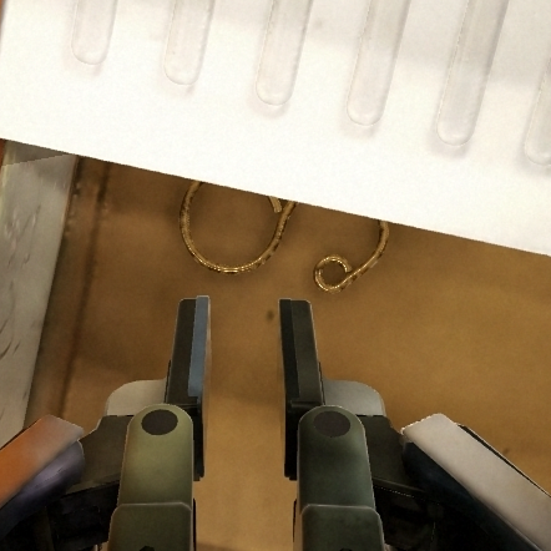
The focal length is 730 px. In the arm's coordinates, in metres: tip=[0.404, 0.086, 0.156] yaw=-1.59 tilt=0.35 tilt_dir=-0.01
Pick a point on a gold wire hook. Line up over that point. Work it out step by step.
Gold wire hook: pixel (283, 221)
Going straight down, the gripper lands at: (244, 272)
Offset right in the picture ~ 0.014 m
Offset up in the picture ~ 0.018 m
Picture right, in the arm's axes = (cos(yaw), sin(yaw)) = (cos(-1.59), sin(-1.59)) = (-0.019, -1.000)
Picture up, in the arm's axes = (-sin(yaw), cos(yaw)) = (1.000, -0.019)
Move = offset right * picture right + offset up * picture up = 0.014 * (-0.019, -1.000) + 0.018 * (1.000, -0.019) = (0.018, -0.014) m
New position = tip + move = (0.404, 0.086) + (0.018, -0.014) = (0.422, 0.072) m
Distance to move = sqrt(0.018**2 + (-0.014)**2) = 0.023 m
Lined up before moving (within 0.02 m)? 0.023 >= 0.02, so no
